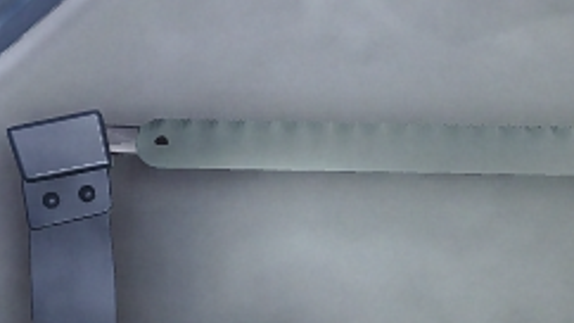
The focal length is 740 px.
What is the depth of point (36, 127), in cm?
16.8
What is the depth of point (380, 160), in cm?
16.8
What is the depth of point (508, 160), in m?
0.170
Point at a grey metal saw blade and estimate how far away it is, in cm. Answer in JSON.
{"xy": [546, 157], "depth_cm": 17.1}
